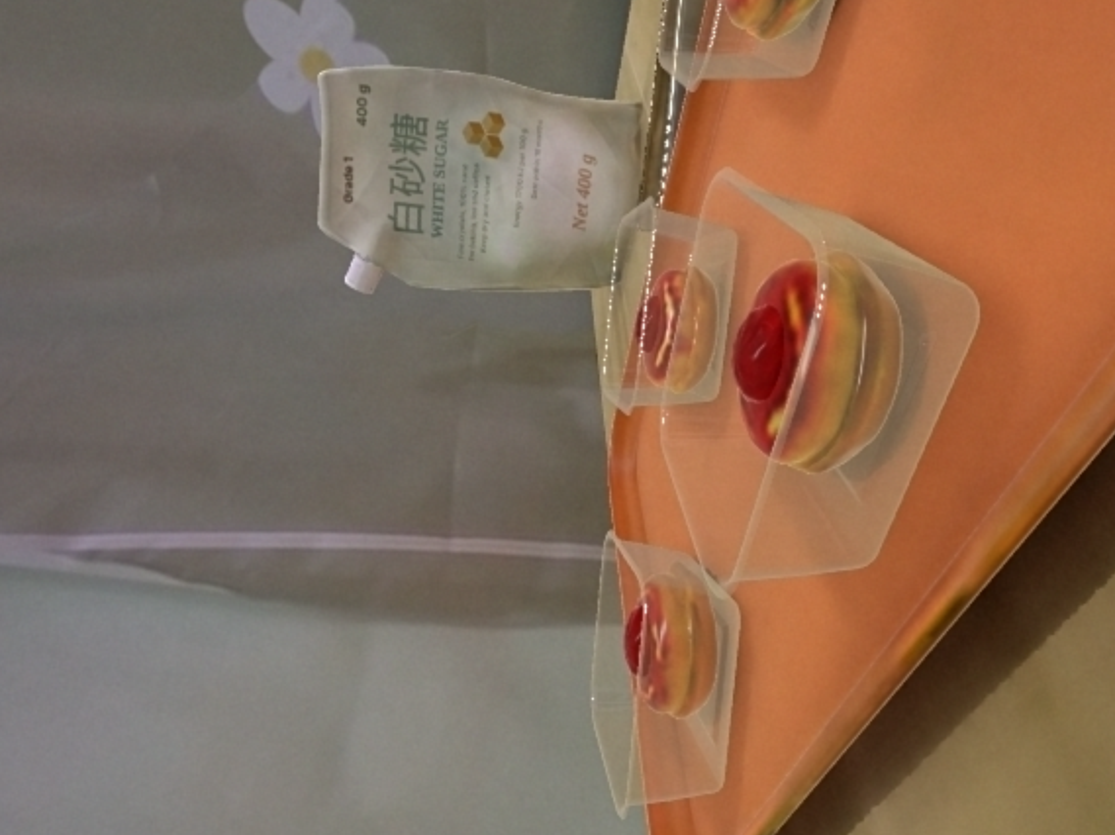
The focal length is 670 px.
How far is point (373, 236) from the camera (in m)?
0.42
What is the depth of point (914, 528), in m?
0.12
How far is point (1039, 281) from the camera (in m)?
0.09
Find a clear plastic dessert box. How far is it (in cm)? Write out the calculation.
Location: (694, 638)
Opposite edges: (652, 803), (674, 550)
Size in pixels = √((674 − 652)² + (803 − 550)²) = 254 px
True size ≈ 7.3 cm
Distance from the camera = focal length × true size ÷ size in pixels = 670 × 7.3 ÷ 254 = 19.3 cm
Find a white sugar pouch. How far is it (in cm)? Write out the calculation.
Location: (532, 208)
Opposite edges: (319, 170), (638, 192)
Size in pixels = √((638 − 319)² + (192 − 170)²) = 320 px
True size ≈ 19.5 cm
Distance from the camera = focal length × true size ÷ size in pixels = 670 × 19.5 ÷ 320 = 40.8 cm
